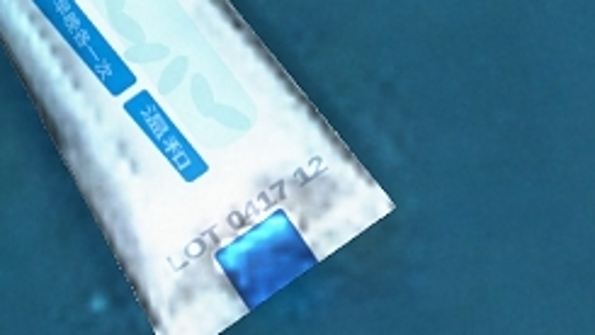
How far is the point at (95, 61) from me, looking through this camera? (in m) Roughly is fine.
Answer:
0.15 m
What's the distance to the point at (338, 105) from the camera position? (in m) Roughly is fine.
Answer:
0.16 m
What's the camera's distance to the point at (81, 105)? (in m) Roughly is fine.
Answer:
0.15 m
From the camera, how far is the point at (290, 69)? (in m) Roughly is fine.
Answer:
0.16 m
Say the depth of the point at (287, 197). (in m) Roughly is fine.
Answer:
0.15 m
Judging from the image, how far is the point at (81, 105) from the point at (183, 263)? (in m) Roughly is fine.
Answer:
0.04 m
Depth estimate for the point at (25, 15), please. (in m) Roughly is fine.
Answer:
0.15 m
